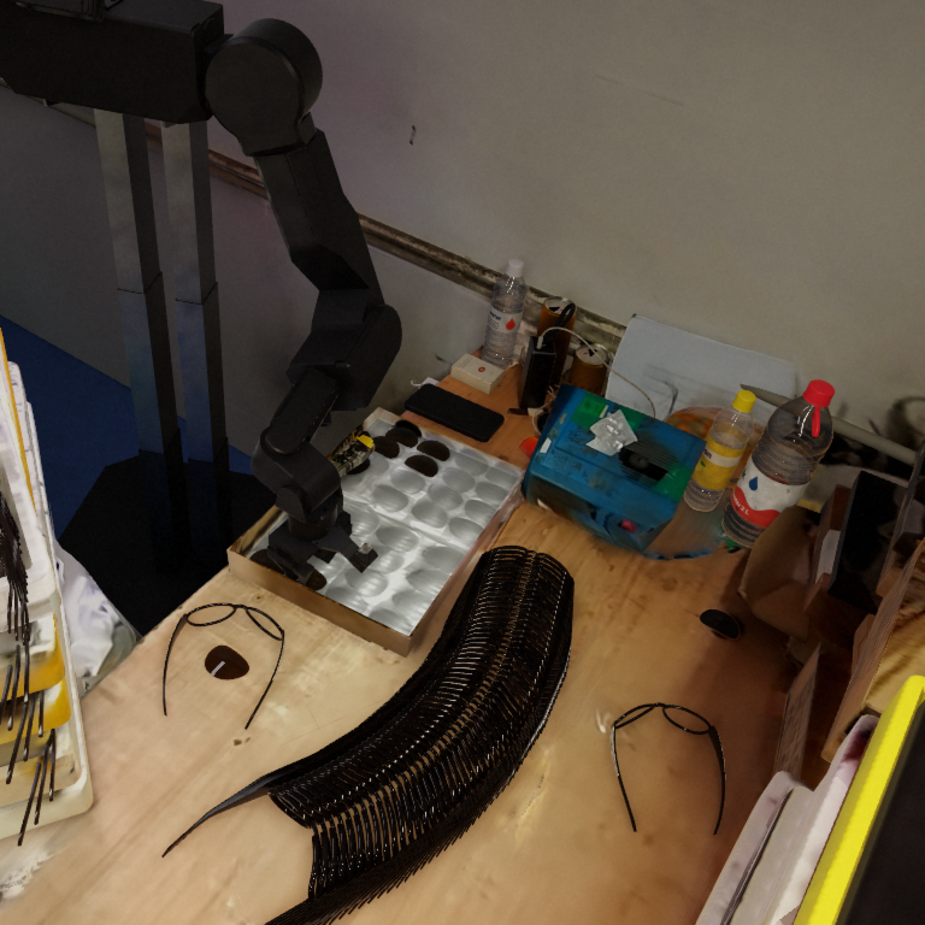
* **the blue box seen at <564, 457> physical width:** 0.24 m
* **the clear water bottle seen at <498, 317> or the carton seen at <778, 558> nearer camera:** the carton
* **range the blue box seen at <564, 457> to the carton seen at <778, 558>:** 0.36 m
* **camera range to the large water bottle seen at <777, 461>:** 1.32 m
